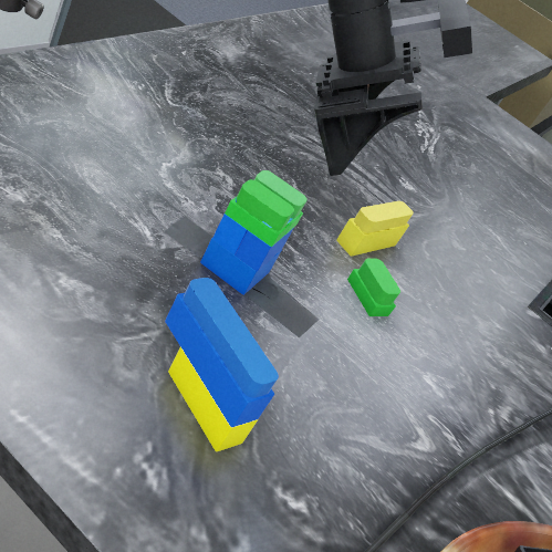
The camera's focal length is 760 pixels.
Looking at this photo, is the green toy block at (378, 279) farther from the camera than the blue stepped toy block at (225, 361)?
yes
Of pixel (90, 252) and the yellow toy block at (372, 227), which one is farther from the camera?
the yellow toy block at (372, 227)
Quick one: pixel (304, 334) or pixel (519, 174), which is farther out from the camera?
pixel (519, 174)
How far into the scene is pixel (263, 540), counting from the camera, in centimetres? Roughly is fine. Don't use digits.
sixty-four centimetres
